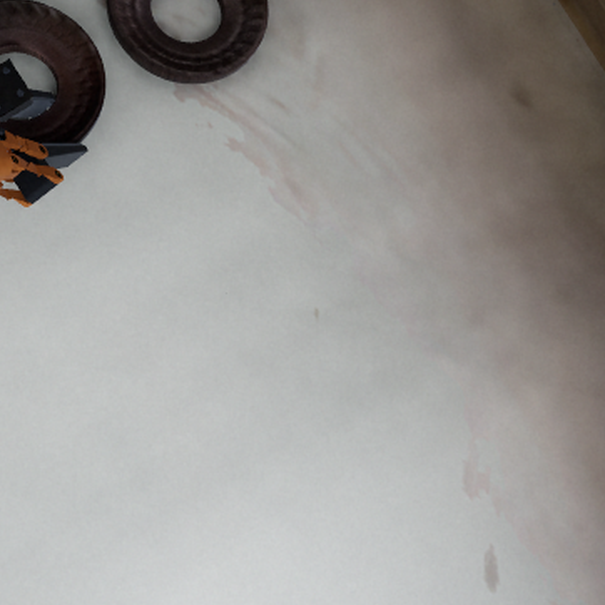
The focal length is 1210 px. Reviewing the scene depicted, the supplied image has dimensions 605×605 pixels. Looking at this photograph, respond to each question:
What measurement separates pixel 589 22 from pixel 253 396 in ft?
1.400

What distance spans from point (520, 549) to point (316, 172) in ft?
1.052

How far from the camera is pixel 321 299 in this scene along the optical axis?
89.7cm

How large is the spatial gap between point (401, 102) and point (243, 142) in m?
0.134

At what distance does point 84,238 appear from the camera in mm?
863

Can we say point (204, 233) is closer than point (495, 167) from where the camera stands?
Yes

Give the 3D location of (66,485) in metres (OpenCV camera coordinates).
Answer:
(-0.161, 0.125, 0.823)

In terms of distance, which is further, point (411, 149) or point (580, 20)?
point (580, 20)

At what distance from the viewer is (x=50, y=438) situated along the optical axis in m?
0.828

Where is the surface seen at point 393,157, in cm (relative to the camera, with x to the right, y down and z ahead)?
(7.1, -11.2, 93.6)

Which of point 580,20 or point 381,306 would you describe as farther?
point 580,20

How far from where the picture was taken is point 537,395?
923 mm

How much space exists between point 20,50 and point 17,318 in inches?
7.60

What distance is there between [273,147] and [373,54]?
0.117 metres

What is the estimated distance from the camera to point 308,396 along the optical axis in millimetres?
878

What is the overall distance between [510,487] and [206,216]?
0.304 meters

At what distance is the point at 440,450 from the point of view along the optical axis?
89.4 centimetres

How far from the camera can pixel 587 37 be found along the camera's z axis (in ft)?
3.290

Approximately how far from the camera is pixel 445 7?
97.6 centimetres

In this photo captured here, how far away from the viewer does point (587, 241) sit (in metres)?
0.962

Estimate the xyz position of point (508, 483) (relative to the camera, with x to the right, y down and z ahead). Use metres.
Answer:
(0.155, 0.136, 0.902)
